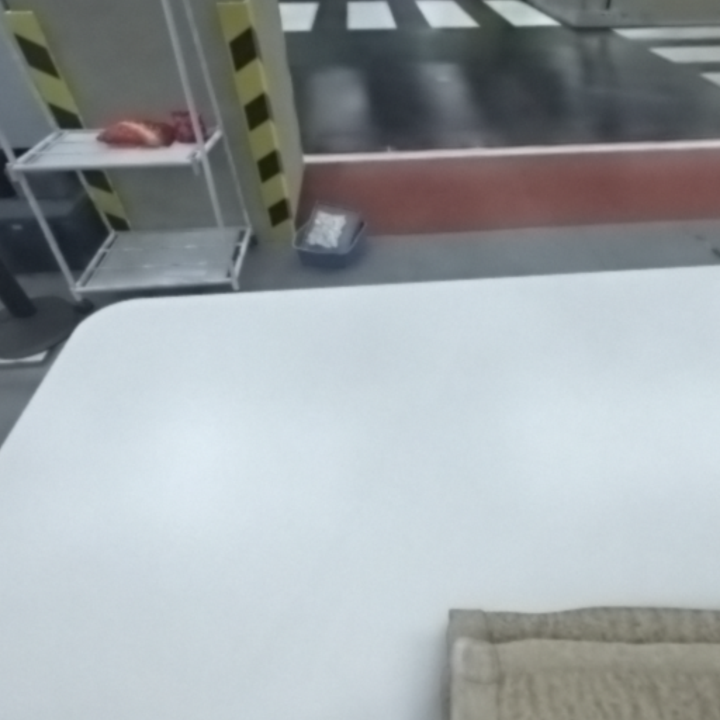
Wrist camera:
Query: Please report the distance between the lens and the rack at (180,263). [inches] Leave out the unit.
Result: 72.7
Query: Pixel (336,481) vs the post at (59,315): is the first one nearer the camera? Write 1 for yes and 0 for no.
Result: 1
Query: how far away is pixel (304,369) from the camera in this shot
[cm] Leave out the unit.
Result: 34.1
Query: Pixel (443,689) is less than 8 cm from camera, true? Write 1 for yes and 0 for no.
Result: 0
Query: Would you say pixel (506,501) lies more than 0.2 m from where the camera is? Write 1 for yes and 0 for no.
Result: 1
